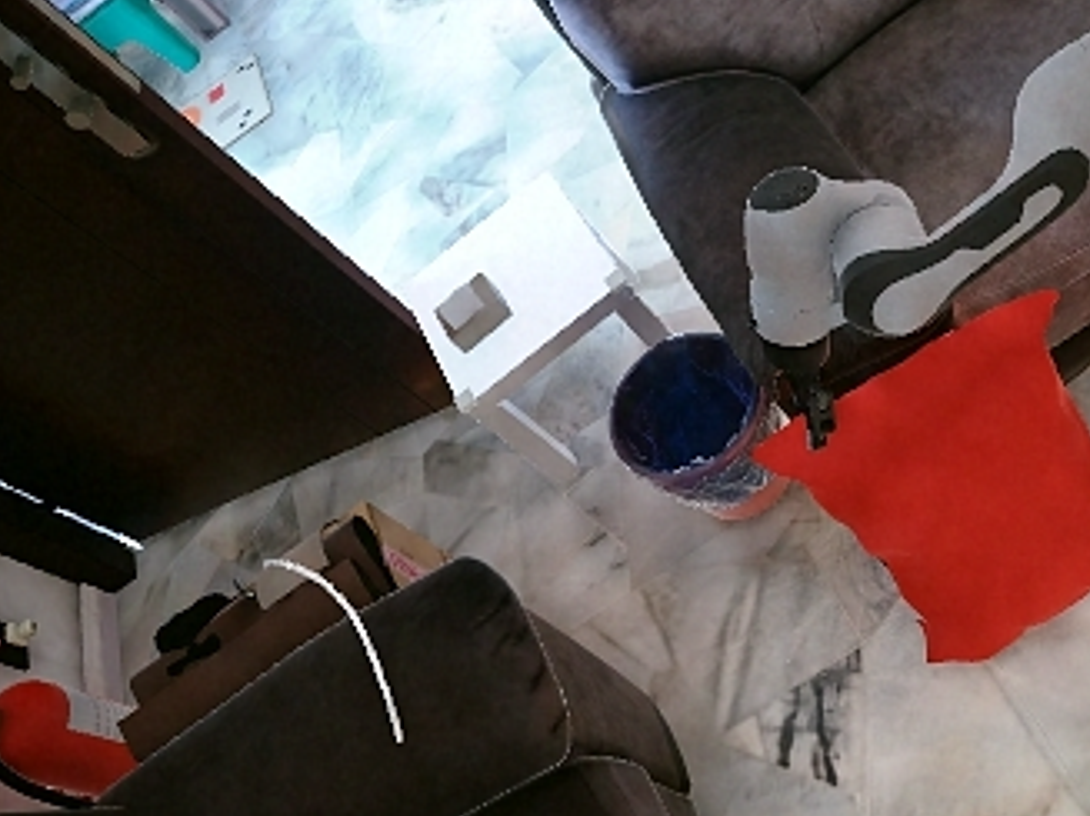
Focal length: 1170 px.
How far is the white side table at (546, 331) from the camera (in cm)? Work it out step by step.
True size ≈ 36.7 cm
Edge pixels: (456, 407), (626, 266)
Size in the image = √((626 − 456)² + (407 − 266)²) = 221 px
Distance = focal length × true size / size in the image = 1170 × 36.7 / 221 = 194.3 cm
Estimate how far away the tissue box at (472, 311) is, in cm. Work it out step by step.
True size ≈ 11.5 cm
Edge pixels: (447, 333), (499, 290)
Size in the image = √((499 − 447)² + (333 − 290)²) = 67 px
Distance = focal length × true size / size in the image = 1170 × 11.5 / 67 = 200.8 cm
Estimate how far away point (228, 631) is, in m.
1.694
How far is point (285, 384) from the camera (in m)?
2.270
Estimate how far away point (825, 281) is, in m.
1.208
